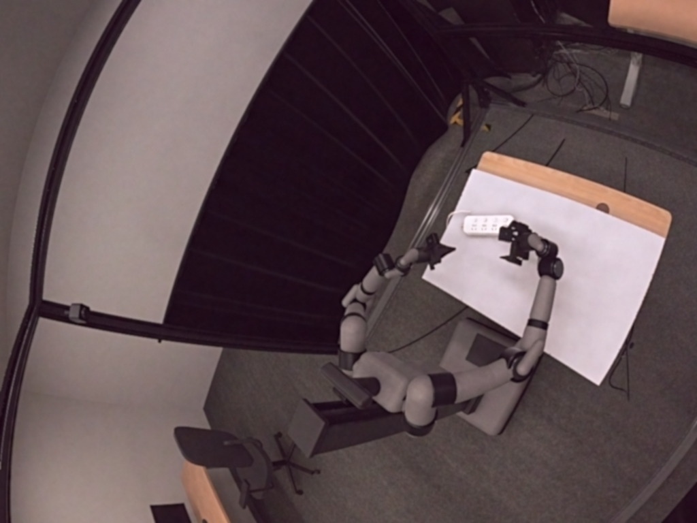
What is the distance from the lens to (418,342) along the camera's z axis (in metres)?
1.960

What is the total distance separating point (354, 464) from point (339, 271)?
1427 mm

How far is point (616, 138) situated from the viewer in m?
1.274

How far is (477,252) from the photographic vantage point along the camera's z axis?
1146mm

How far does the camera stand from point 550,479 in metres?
1.158

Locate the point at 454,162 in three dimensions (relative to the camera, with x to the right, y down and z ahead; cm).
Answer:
(70.2, -65.7, 199.3)

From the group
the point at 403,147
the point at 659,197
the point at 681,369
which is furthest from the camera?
the point at 403,147

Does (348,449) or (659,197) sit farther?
(348,449)

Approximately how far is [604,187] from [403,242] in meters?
1.483

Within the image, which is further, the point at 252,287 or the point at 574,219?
the point at 252,287

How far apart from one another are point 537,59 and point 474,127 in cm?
65.6

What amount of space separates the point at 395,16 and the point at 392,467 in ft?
9.119

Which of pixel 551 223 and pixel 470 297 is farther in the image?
pixel 470 297

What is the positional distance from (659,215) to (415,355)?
1.578 m

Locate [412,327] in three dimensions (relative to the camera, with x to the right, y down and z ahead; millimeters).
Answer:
(410, 424, 2024)

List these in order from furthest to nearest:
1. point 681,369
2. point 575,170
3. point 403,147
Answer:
point 403,147 → point 575,170 → point 681,369

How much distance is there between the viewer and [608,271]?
0.785 metres

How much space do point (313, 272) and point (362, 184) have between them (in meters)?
0.616

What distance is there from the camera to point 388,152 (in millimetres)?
1986

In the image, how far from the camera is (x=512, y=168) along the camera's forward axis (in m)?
1.118

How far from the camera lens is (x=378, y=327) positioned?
87.38 inches

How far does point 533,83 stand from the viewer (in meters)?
1.674

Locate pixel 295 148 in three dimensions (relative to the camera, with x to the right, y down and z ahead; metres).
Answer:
(-0.256, -0.547, 1.486)
